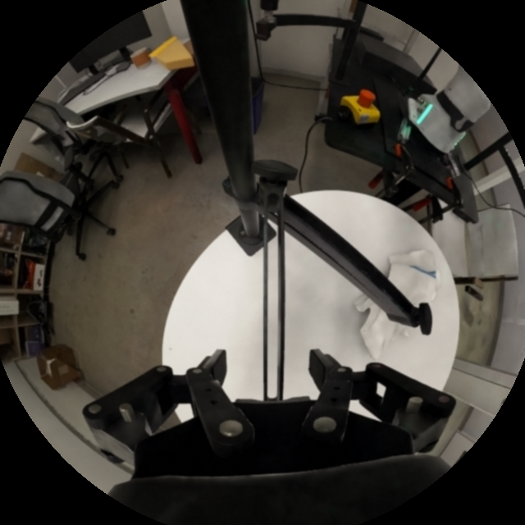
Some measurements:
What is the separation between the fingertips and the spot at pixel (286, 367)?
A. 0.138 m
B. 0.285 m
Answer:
B. 0.285 m
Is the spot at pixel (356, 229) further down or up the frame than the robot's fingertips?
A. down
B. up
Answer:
B. up
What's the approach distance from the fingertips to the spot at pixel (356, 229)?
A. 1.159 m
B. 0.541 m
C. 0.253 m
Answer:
C. 0.253 m
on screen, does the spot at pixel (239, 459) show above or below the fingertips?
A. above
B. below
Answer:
B. below
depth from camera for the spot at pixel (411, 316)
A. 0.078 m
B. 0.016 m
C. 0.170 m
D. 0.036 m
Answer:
C. 0.170 m
